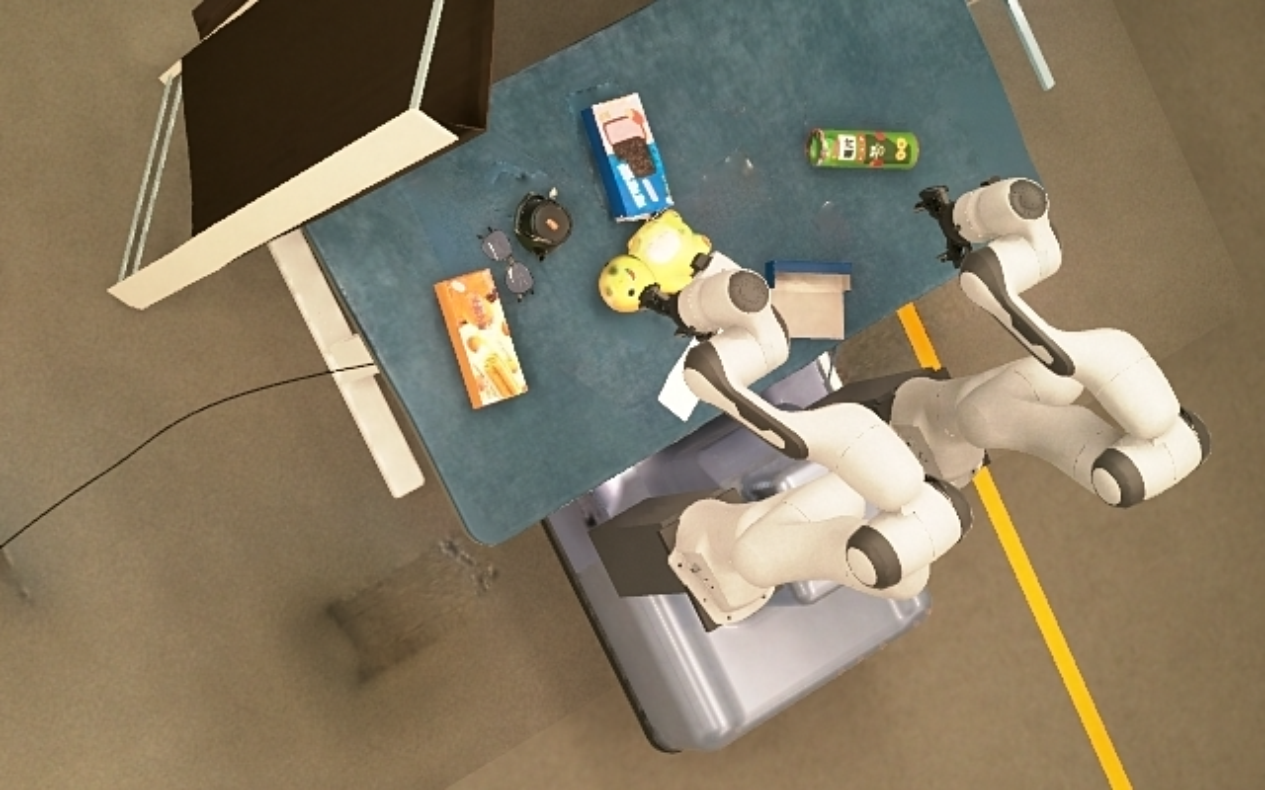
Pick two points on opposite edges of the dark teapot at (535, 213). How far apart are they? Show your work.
Actual size ≈ 11.2 cm
Endpoints: (525, 195), (556, 248)
Apparent size = √((556 - 525)² + (248 - 195)²) = 61 px
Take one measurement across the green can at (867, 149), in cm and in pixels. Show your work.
Actual size ≈ 21.2 cm
Endpoints: (806, 147), (918, 151)
Apparent size = √((918 - 806)² + (151 - 147)²) = 112 px
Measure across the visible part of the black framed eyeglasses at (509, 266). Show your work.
Actual size ≈ 12.3 cm
Endpoints: (488, 233), (527, 292)
Apparent size = √((527 - 488)² + (292 - 233)²) = 71 px
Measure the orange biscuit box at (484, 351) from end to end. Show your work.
Actual size ≈ 22.2 cm
Endpoints: (461, 276), (500, 400)
Apparent size = √((500 - 461)² + (400 - 276)²) = 130 px
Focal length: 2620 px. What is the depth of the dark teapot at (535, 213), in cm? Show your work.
Depth = focal length · actual size / apparent size = 2620 · 11.2 / 61 = 481.0 cm
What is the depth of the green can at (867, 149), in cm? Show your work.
Depth = focal length · actual size / apparent size = 2620 · 21.2 / 112 = 495.9 cm
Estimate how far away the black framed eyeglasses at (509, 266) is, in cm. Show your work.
Depth = focal length · actual size / apparent size = 2620 · 12.3 / 71 = 453.9 cm
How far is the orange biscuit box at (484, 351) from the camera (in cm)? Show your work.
Depth = focal length · actual size / apparent size = 2620 · 22.2 / 130 = 447.4 cm
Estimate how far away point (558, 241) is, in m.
4.55
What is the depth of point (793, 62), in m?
4.84
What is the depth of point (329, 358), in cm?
515.2
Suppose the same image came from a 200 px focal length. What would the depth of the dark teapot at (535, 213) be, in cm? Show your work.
Depth = focal length · actual size / apparent size = 200 · 11.2 / 61 = 36.7 cm
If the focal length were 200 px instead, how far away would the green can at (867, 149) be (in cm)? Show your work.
Depth = focal length · actual size / apparent size = 200 · 21.2 / 112 = 37.9 cm
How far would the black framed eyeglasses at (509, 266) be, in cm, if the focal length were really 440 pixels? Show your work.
Depth = focal length · actual size / apparent size = 440 · 12.3 / 71 = 76.2 cm
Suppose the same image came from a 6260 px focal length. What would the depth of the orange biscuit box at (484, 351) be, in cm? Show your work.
Depth = focal length · actual size / apparent size = 6260 · 22.2 / 130 = 1069.0 cm
